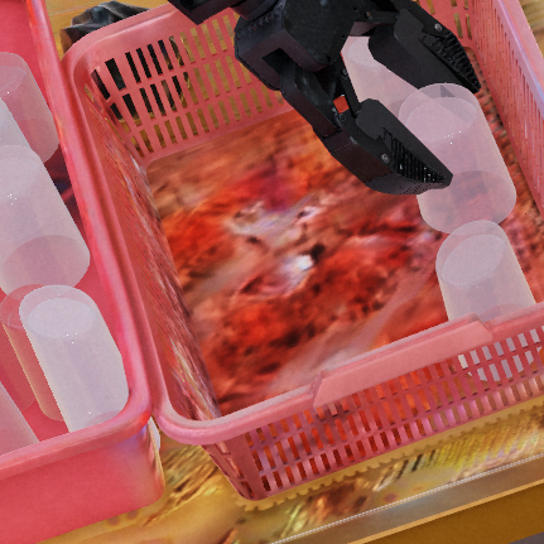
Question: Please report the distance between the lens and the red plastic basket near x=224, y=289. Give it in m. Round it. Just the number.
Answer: 2.6

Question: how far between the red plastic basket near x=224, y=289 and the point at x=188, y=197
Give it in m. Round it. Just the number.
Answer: 0.1

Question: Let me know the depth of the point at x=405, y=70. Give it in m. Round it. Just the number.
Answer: 2.5

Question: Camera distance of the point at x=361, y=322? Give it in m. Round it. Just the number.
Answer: 2.5

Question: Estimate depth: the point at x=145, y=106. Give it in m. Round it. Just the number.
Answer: 2.7

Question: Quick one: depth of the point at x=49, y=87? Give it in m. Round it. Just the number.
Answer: 2.6

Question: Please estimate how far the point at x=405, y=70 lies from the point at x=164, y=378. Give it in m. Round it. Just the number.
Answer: 0.3

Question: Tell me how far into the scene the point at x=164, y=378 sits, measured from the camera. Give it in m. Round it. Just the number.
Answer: 2.4

